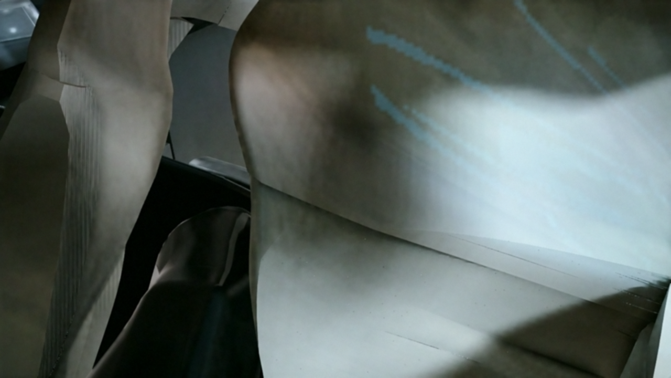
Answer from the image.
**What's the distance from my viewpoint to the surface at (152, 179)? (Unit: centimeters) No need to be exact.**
7 cm

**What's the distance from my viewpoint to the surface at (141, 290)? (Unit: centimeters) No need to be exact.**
35 cm

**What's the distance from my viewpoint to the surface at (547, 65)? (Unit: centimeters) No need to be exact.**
5 cm

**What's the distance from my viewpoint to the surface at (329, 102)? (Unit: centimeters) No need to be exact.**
5 cm

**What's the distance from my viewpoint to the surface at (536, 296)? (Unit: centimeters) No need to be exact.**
5 cm

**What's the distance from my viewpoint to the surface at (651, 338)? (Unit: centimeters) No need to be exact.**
5 cm

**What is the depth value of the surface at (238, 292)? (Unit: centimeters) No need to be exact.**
8 cm

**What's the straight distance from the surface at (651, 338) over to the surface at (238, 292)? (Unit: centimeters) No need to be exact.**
5 cm

